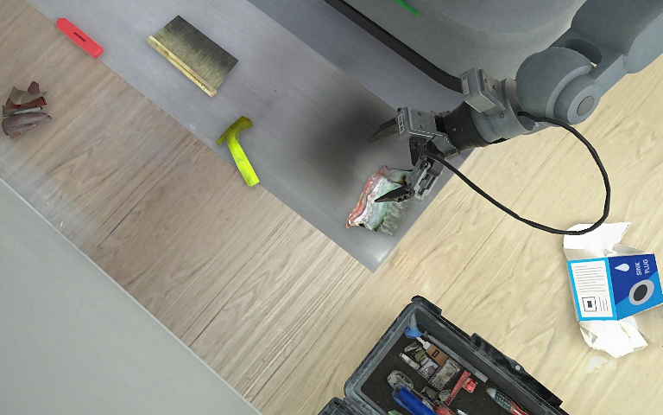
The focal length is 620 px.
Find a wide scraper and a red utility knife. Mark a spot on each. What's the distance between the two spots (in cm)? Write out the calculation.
Wide scraper: pixel (198, 51), depth ≈ 133.8 cm
Red utility knife: pixel (72, 35), depth ≈ 135.3 cm
Gap in the image plane ≈ 27.7 cm
Depth gap = 135.3 − 133.8 = 1.5 cm
Straight-line distance = √(gap in the image plane² + depth gap²) = √(27.7² + 1.5²) = 27.7 cm
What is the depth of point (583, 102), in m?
0.74
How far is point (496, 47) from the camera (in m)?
1.06
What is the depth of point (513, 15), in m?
1.03
